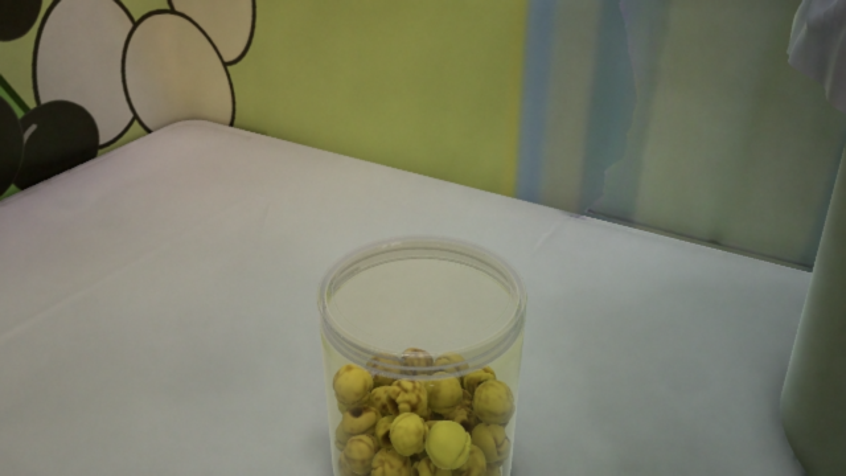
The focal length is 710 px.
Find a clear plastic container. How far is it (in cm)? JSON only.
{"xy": [438, 303], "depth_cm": 32.3}
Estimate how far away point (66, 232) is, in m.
0.61
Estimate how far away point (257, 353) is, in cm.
47.5
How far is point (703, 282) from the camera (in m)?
0.55
